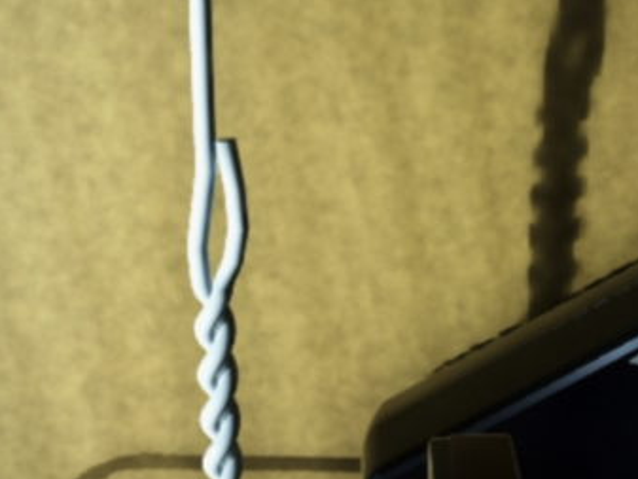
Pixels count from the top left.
> What distance is the white wire near (220, 459) from the camera at?
[a] 2.2 cm
[b] 4.0 cm
[c] 7.3 cm
[d] 13.3 cm
[d] 13.3 cm
> What distance is the surface at (489, 326) from the camera at?
[a] 4.9 cm
[b] 8.9 cm
[c] 16.1 cm
[d] 2.7 cm
[c] 16.1 cm
> What distance is the surface at (17, 411) from the camera at?
[a] 7.7 cm
[b] 36.6 cm
[c] 3.5 cm
[d] 16.8 cm
[d] 16.8 cm
> What distance is the surface at (512, 247) from the camera at?
[a] 15.8 cm
[b] 45.3 cm
[c] 31.9 cm
[d] 22.4 cm
[a] 15.8 cm
> What distance is the surface at (559, 165) from the camera at?
[a] 10.7 cm
[b] 15.4 cm
[b] 15.4 cm
> What distance is the surface at (455, 271) from the camera at?
[a] 15.9 cm
[b] 3.6 cm
[c] 7.6 cm
[a] 15.9 cm
